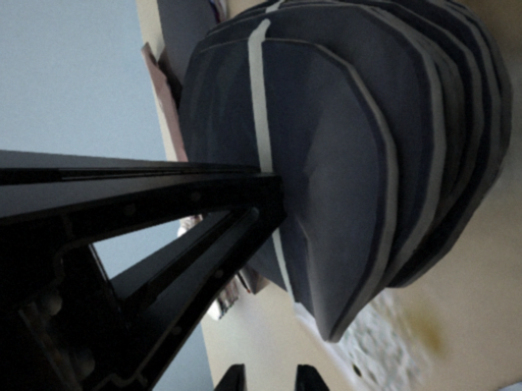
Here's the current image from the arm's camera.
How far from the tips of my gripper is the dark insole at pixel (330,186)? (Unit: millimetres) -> 49 mm
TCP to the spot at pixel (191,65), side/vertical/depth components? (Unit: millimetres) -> Left by 29 mm, up by 70 mm and forward by 81 mm
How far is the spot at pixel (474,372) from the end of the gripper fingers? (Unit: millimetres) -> 106 mm
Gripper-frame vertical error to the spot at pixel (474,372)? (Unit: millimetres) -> Down by 44 mm
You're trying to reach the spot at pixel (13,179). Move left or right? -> Left
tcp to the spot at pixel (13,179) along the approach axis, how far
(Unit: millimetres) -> 21 mm
